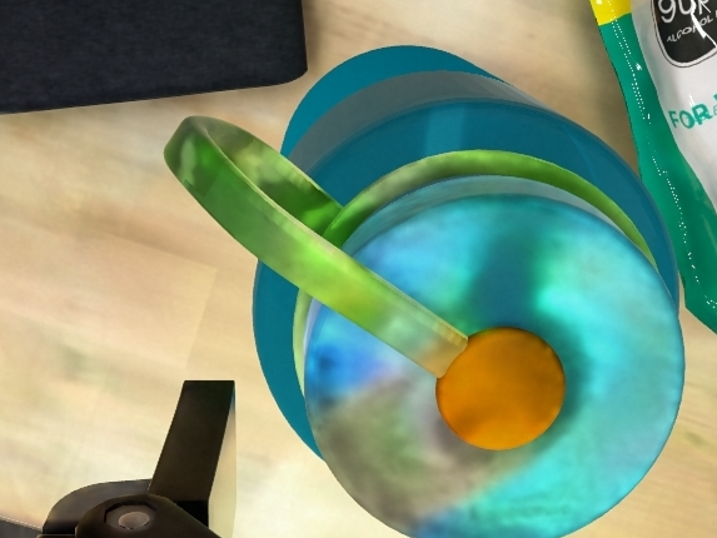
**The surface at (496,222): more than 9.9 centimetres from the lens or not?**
Yes

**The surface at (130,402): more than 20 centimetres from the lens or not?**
Yes

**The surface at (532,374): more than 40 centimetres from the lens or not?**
No

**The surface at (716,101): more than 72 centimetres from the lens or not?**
No

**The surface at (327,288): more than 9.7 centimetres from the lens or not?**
Yes

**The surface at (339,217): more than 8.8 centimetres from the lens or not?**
Yes

